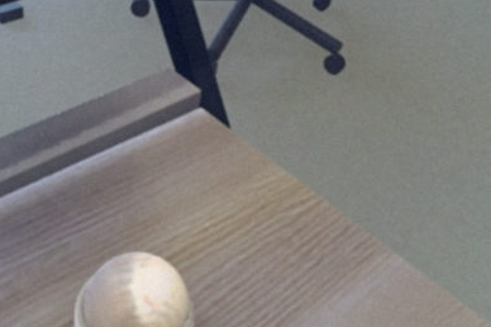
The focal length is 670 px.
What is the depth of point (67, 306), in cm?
33.9
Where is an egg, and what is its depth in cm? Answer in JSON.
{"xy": [133, 292], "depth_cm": 25.4}
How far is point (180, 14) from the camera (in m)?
0.465
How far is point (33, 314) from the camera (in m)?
0.333
